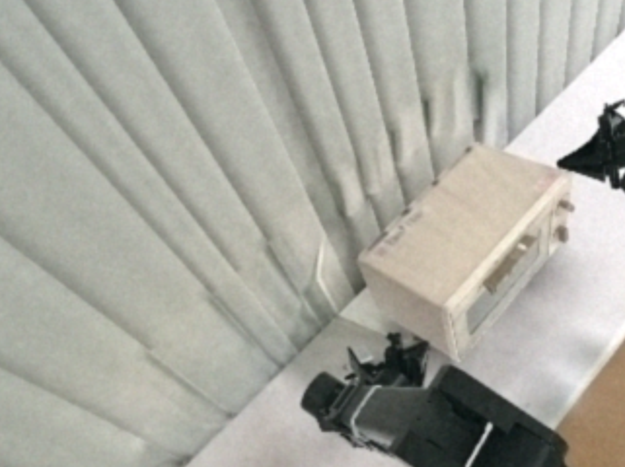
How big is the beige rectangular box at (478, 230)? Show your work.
True span ≈ 38.9 cm
Edges: (397, 321), (539, 163)
Span in pixels = √((539 − 397)² + (321 − 163)²) = 212 px
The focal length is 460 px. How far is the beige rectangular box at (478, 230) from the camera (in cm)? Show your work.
Depth = focal length × true span / span in pixels = 460 × 38.9 / 212 = 84.4 cm
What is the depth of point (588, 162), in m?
0.812
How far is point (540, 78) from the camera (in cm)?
116.1
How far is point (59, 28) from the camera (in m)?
0.475
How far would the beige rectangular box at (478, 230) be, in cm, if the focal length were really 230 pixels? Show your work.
Depth = focal length × true span / span in pixels = 230 × 38.9 / 212 = 42.2 cm
